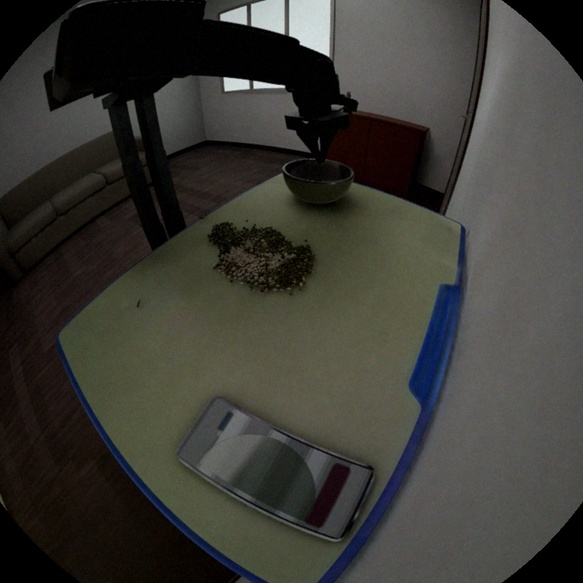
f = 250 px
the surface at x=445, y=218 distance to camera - 0.46 m
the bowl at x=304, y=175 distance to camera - 0.50 m
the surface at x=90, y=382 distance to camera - 0.21 m
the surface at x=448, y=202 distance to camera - 1.24 m
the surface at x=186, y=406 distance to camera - 0.21 m
